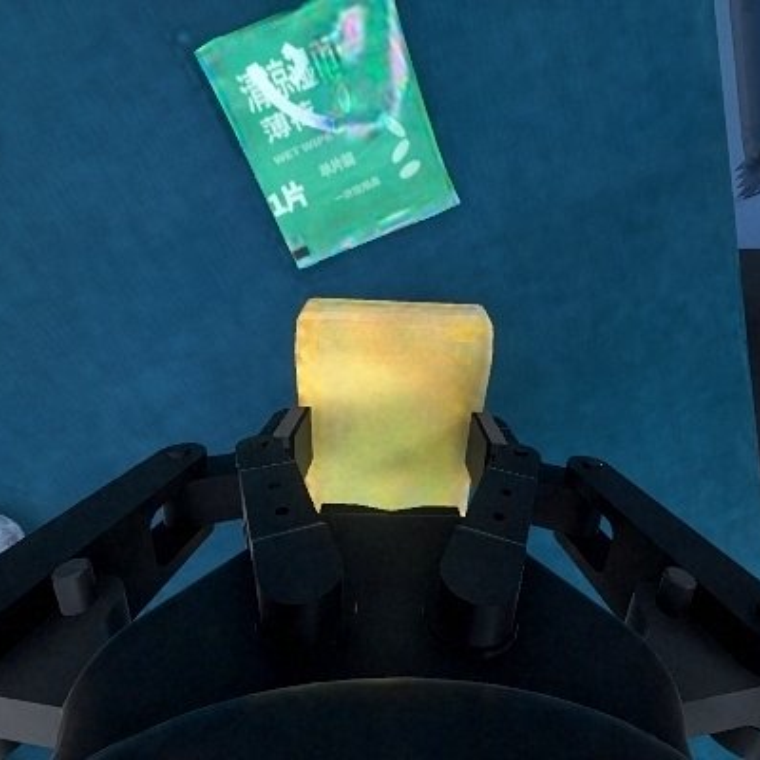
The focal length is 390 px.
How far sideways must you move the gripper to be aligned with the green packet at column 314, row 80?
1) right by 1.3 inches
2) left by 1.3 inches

2

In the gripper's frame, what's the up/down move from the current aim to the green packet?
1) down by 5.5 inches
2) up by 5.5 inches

2

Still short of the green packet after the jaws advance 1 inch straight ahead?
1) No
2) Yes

2

